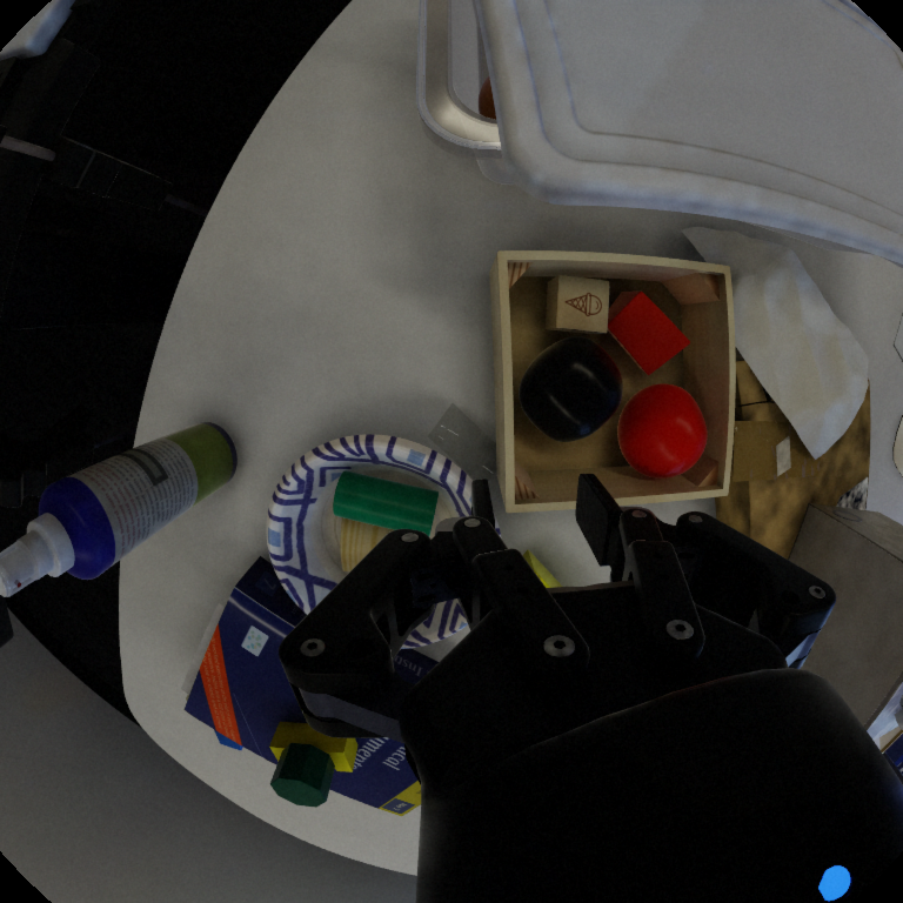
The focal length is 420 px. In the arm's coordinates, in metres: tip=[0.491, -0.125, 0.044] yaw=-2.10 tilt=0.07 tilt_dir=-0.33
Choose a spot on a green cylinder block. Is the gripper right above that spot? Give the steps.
Green cylinder block: at (412, 500)
Where the gripper would land: (509, 444)
Gap right in the picture ≈ -0.058 m
Gap up in the picture ≈ -0.025 m
Picture right, in the arm's axes = (cos(yaw), sin(yaw)) = (cos(-2.10), sin(-2.10)) = (-0.505, -0.863)
Picture up, in the arm's axes = (-sin(yaw), cos(yaw)) = (0.863, -0.505)
Move = gap right × picture right + gap up × picture up = -0.058 × (-0.505, -0.863) + (-0.025) × (0.863, -0.505) = (0.008, 0.063) m
Goal = tip + move = (0.491, -0.125) + (0.008, 0.063) = (0.499, -0.062) m
Distance to move = √(0.008² + 0.063²) = 0.064 m
Lined up (within 0.02 m)? 0.064 ≥ 0.02, so no
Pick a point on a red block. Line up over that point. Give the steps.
Red block: at (656, 340)
Where the gripper would land: (509, 444)
Gap right in the picture ≈ 0.082 m
Gap up in the picture ≈ 0.065 m
Picture right, in the arm's axes = (cos(yaw), sin(yaw)) = (cos(-2.10), sin(-2.10)) = (-0.505, -0.863)
Picture up, in the arm's axes = (-sin(yaw), cos(yaw)) = (0.863, -0.505)
Move = gap right × picture right + gap up × picture up = 0.082 × (-0.505, -0.863) + 0.065 × (0.863, -0.505) = (0.015, -0.104) m
Goal = tip + move = (0.491, -0.125) + (0.015, -0.104) = (0.506, -0.229) m
Distance to move = √(0.015² + (-0.104)²) = 0.105 m
Lined up already (within 0.02 m)? 0.105 ≥ 0.02, so no
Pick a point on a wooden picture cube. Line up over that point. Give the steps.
Wooden picture cube: at (586, 302)
Where the gripper would land: (509, 444)
Gap right in the picture ≈ 0.039 m
Gap up in the picture ≈ 0.084 m
Picture right, in the arm's axes = (cos(yaw), sin(yaw)) = (cos(-2.10), sin(-2.10)) = (-0.505, -0.863)
Picture up, in the arm's axes = (-sin(yaw), cos(yaw)) = (0.863, -0.505)
Move = gap right × picture right + gap up × picture up = 0.039 × (-0.505, -0.863) + 0.084 × (0.863, -0.505) = (0.053, -0.076) m
Goal = tip + move = (0.491, -0.125) + (0.053, -0.076) = (0.544, -0.201) m
Distance to move = √(0.053² + (-0.076)²) = 0.093 m
Lined up already (within 0.02 m)? 0.093 ≥ 0.02, so no
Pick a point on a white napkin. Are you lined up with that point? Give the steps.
White napkin: at (833, 370)
Where the gripper would land: (509, 444)
Gap right in the picture ≈ 0.202 m
Gap up in the picture ≈ 0.058 m
Picture right, in the arm's axes = (cos(yaw), sin(yaw)) = (cos(-2.10), sin(-2.10)) = (-0.505, -0.863)
Picture up, in the arm's axes = (-sin(yaw), cos(yaw)) = (0.863, -0.505)
Move = gap right × picture right + gap up × picture up = 0.202 × (-0.505, -0.863) + 0.058 × (0.863, -0.505) = (-0.052, -0.204) m
Goal = tip + move = (0.491, -0.125) + (-0.052, -0.204) = (0.439, -0.329) m
Distance to move = √((-0.052)² + (-0.204)²) = 0.211 m
Lined up (within 0.02 m)? 0.211 ≥ 0.02, so no
